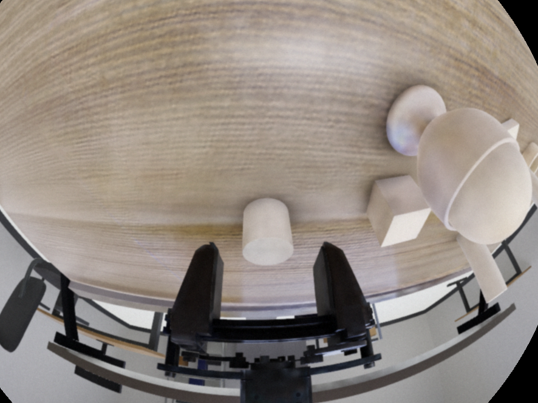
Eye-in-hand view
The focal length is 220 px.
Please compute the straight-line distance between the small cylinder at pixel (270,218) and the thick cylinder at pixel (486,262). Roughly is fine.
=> 0.24 meters
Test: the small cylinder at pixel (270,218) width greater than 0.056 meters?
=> no
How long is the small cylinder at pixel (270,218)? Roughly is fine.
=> 0.04 meters
